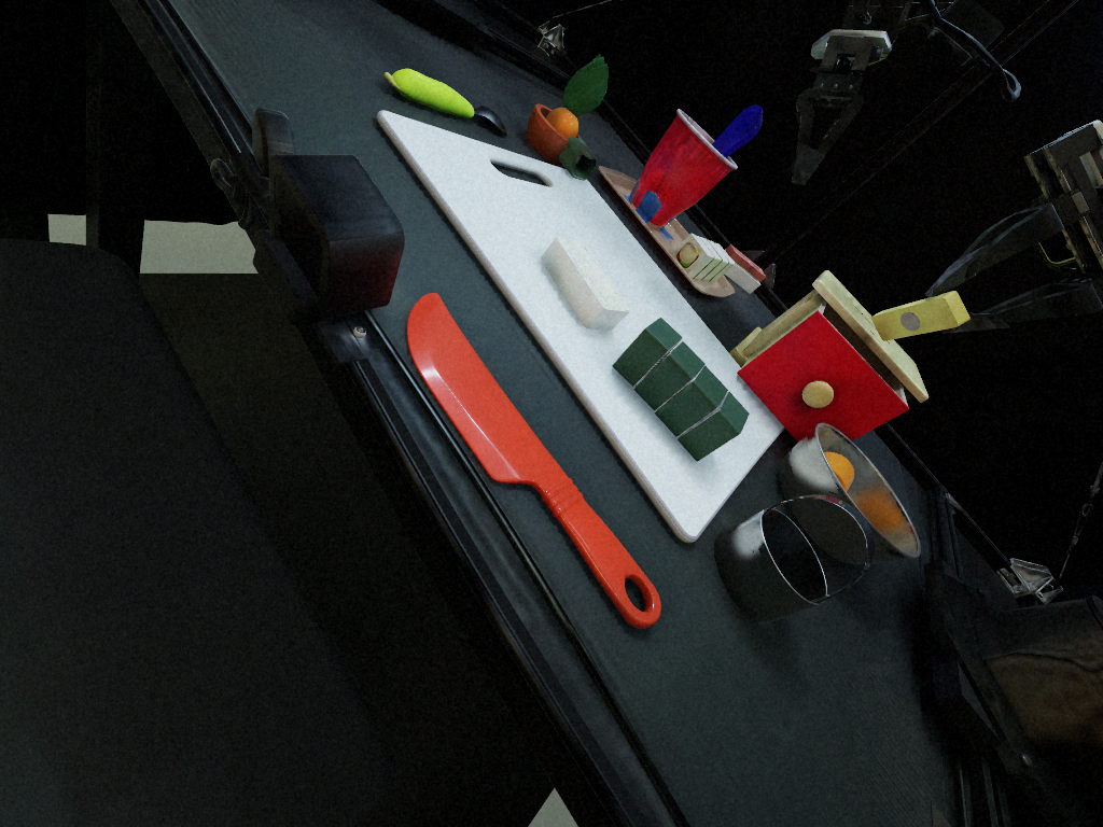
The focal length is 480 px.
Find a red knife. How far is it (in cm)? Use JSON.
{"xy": [446, 356], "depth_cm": 23.9}
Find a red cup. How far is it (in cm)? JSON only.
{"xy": [682, 153], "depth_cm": 55.4}
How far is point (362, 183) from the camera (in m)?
0.192
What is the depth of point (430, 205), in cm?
32.2
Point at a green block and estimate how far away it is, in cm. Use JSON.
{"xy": [639, 366], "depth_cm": 31.7}
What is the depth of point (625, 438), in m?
0.287
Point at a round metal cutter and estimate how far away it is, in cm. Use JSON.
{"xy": [744, 560], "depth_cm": 26.8}
